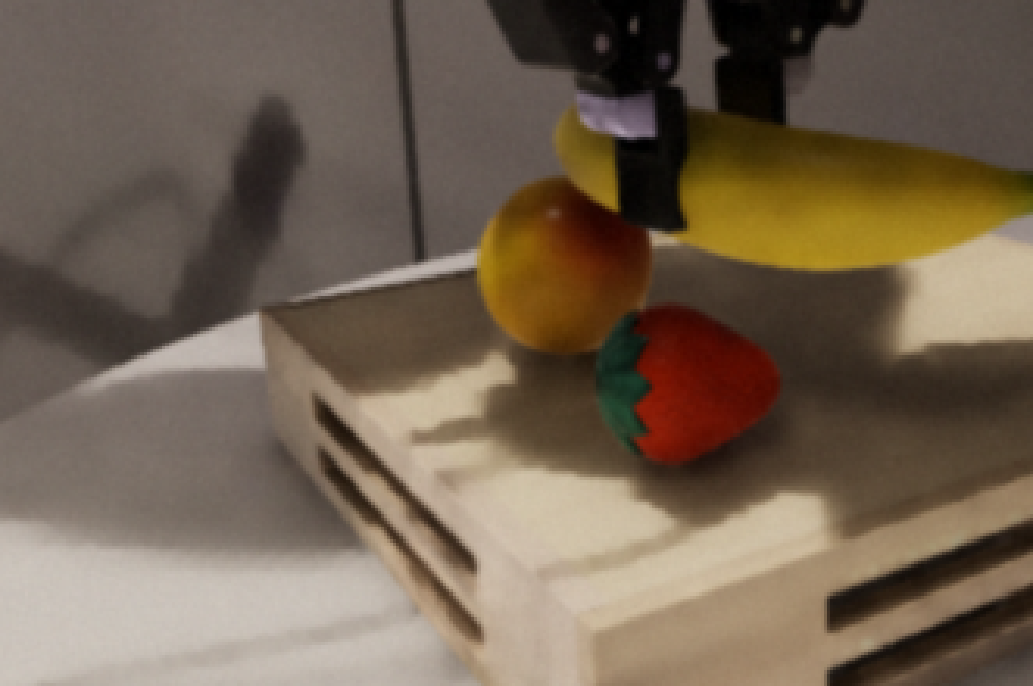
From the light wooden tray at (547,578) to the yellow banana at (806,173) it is 11 centimeters.
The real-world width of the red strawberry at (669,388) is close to 4 centimeters.
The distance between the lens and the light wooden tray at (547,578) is 30 centimeters.
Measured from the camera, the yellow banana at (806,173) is 30 centimeters away.
